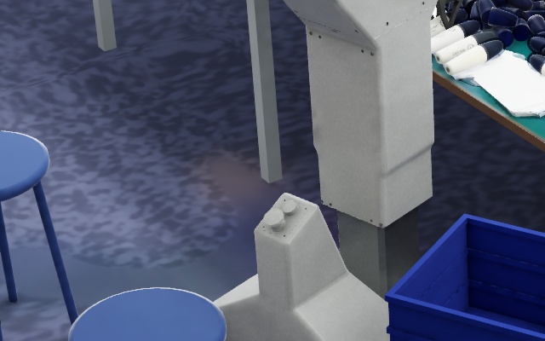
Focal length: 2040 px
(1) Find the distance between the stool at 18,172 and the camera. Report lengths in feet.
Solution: 14.5
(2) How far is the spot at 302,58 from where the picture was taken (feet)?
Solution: 19.2
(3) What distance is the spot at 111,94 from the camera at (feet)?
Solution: 18.8
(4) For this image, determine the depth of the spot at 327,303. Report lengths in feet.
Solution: 12.8
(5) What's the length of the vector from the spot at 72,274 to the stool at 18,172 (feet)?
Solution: 1.9
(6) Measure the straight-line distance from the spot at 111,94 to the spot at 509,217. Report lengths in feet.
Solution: 4.3
